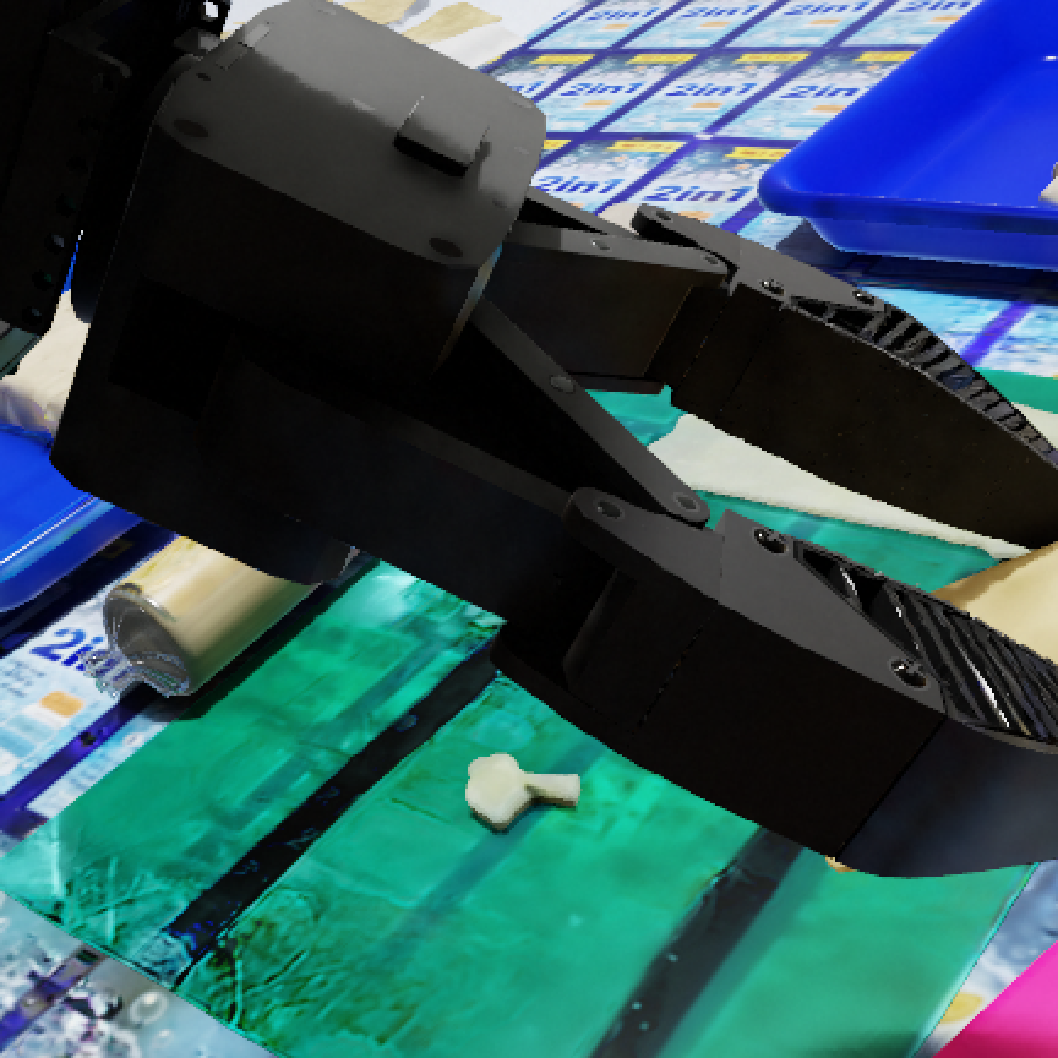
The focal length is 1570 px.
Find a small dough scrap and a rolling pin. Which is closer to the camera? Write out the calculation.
Small dough scrap: at (505, 792), depth ≈ 43.2 cm
Rolling pin: at (184, 615), depth ≈ 49.9 cm
Comparison: 43.2 < 49.9
Closer to the camera: small dough scrap
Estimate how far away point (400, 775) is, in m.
0.458
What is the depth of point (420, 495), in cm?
19.7
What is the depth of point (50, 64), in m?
0.203
